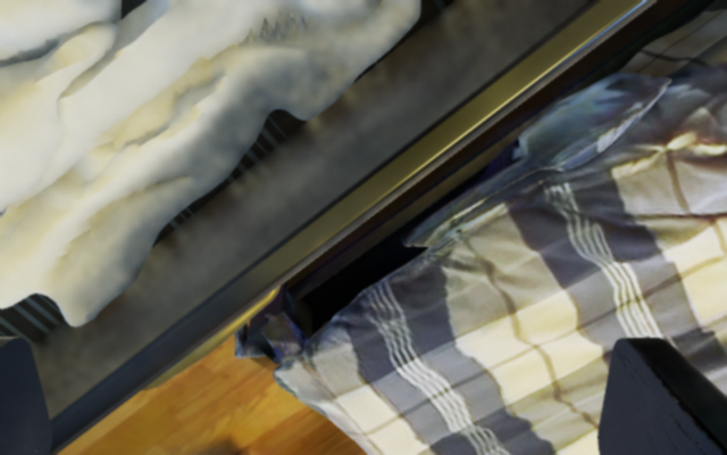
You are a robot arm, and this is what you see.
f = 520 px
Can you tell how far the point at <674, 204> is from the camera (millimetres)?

That's 737 mm.

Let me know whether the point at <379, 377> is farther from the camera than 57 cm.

yes

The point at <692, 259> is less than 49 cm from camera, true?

no

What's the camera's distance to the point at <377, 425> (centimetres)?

Its depth is about 85.8 cm.

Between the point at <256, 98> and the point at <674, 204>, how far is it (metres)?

0.731 m or so.

